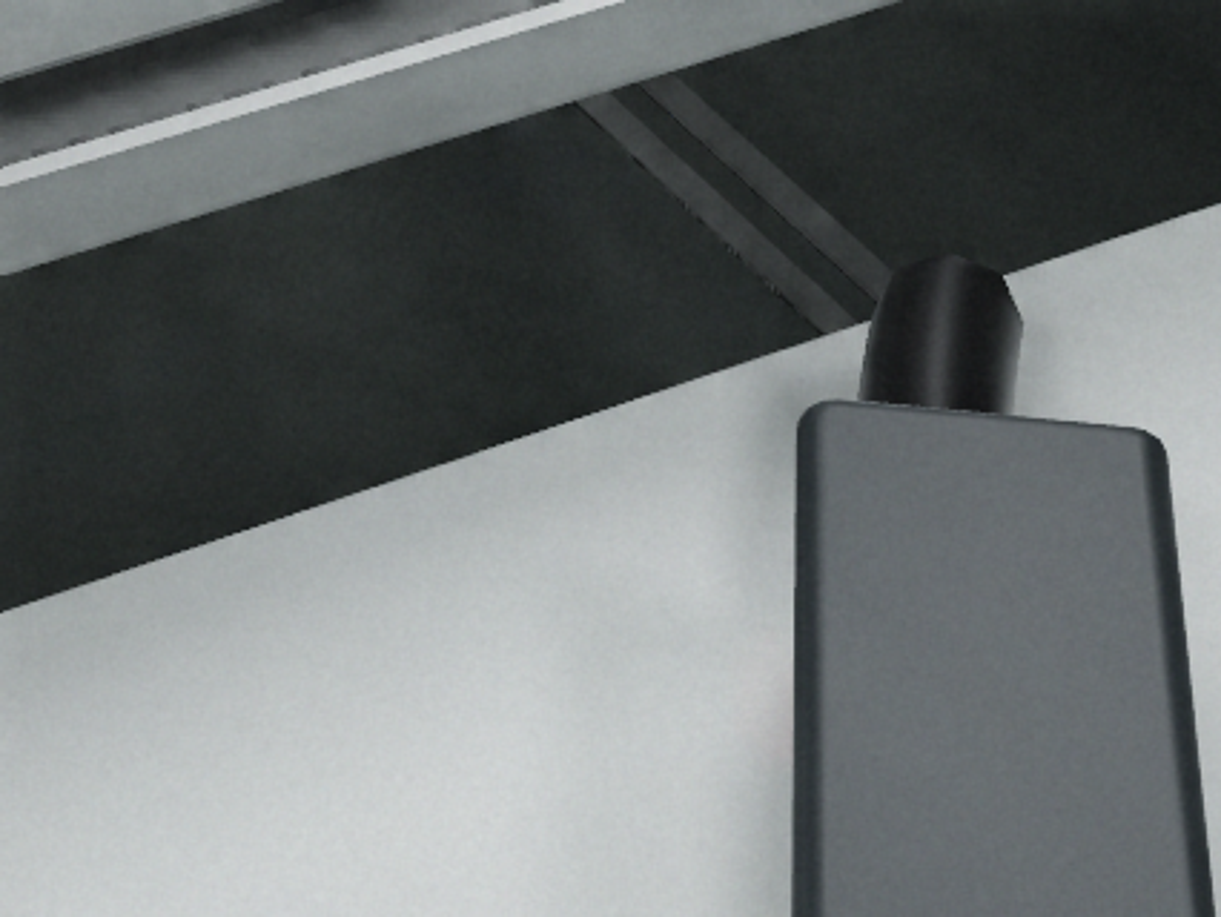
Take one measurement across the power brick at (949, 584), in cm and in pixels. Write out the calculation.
Real size ~ 3.9 cm
Opposite edges: (794, 584), (1180, 584)
Size in pixels = 1180 - 794 = 386 px
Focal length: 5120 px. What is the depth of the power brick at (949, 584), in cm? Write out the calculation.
Depth = focal length * real size / size in pixels = 5120 * 3.9 / 386 = 51.7 cm
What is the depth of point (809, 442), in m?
0.547
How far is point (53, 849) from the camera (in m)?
0.545
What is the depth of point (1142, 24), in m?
1.837
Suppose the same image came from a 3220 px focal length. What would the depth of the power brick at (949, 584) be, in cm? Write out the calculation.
Depth = focal length * real size / size in pixels = 3220 * 3.9 / 386 = 32.5 cm
